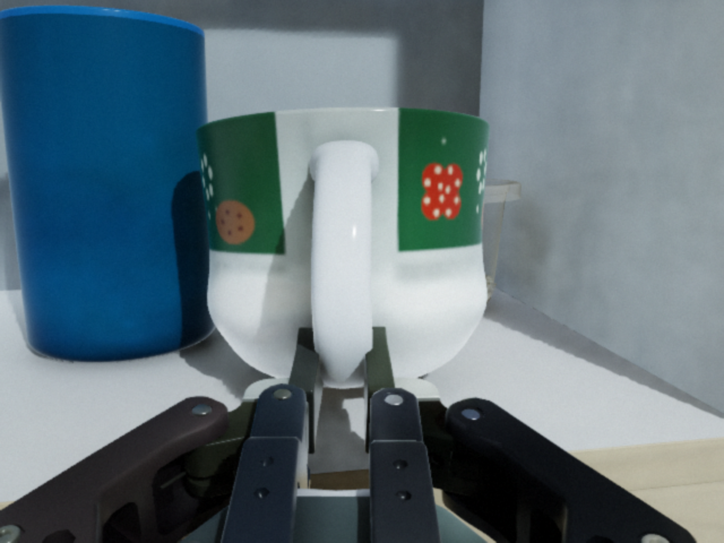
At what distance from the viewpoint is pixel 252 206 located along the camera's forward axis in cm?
20.9

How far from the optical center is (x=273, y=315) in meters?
0.208

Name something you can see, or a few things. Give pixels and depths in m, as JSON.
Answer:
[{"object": "big white mug", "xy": [324, 256], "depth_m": 0.166}]

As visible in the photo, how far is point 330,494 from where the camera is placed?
0.122m

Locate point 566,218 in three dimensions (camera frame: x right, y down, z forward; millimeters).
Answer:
(112, -29, 334)

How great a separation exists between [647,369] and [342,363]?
0.527 feet

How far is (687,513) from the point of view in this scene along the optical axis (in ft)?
0.692

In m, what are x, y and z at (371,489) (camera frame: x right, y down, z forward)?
(0.002, 0.041, 0.115)

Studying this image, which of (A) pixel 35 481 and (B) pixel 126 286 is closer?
(A) pixel 35 481

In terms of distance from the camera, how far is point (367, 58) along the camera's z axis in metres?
0.431

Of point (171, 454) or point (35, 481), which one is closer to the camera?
point (171, 454)

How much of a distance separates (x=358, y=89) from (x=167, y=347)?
23.9cm

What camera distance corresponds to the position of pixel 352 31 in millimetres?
425

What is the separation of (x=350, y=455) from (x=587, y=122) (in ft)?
0.698

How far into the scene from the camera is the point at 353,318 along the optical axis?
168 millimetres

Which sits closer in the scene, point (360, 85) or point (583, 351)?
point (583, 351)

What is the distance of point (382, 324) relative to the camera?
204mm

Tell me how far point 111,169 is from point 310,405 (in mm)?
155
